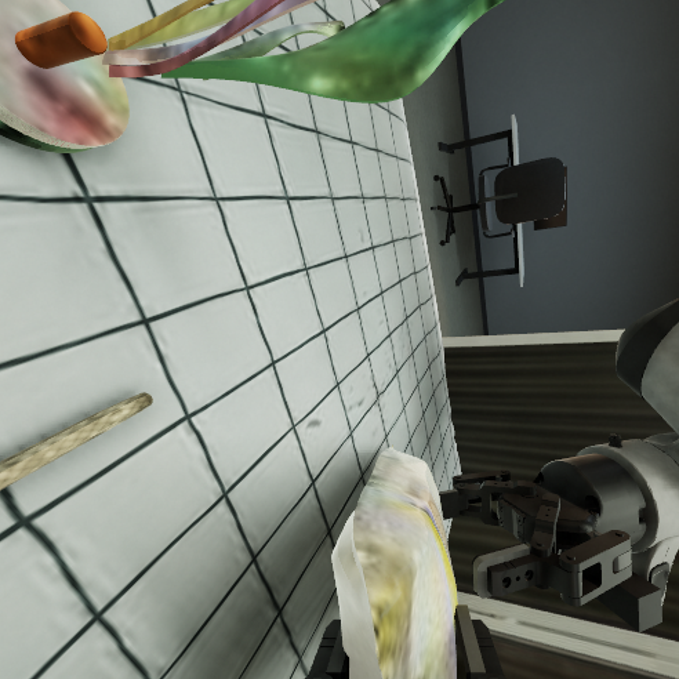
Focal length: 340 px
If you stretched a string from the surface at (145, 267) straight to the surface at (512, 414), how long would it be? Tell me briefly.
The actual distance between the surface at (145, 267) and the surface at (512, 414) is close to 71.0cm.
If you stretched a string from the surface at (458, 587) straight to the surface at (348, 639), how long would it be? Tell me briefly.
The actual distance between the surface at (458, 587) and the surface at (348, 639) is close to 67.7cm.
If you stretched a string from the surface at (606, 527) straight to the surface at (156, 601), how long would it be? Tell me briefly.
The actual distance between the surface at (606, 527) and the surface at (156, 601) is close to 27.1cm.
